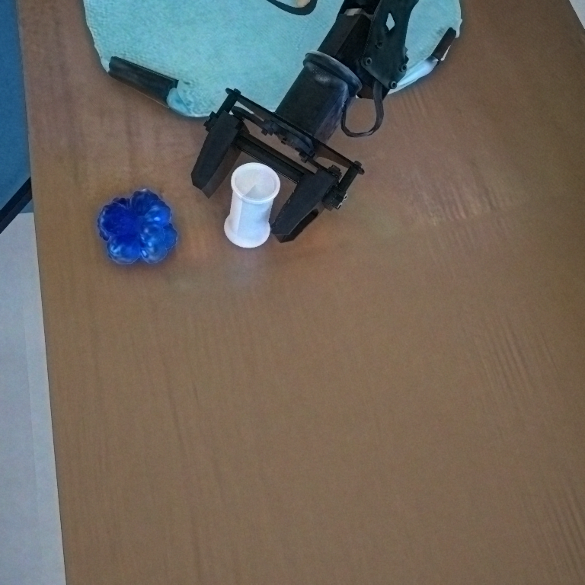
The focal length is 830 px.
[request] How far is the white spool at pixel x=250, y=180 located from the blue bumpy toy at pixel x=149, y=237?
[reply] Roughly 69 mm.
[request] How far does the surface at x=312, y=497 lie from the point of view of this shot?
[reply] Roughly 451 mm.
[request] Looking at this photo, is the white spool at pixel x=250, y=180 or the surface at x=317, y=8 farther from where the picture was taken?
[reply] The surface at x=317, y=8.
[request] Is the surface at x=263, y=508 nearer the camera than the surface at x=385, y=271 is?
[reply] Yes.
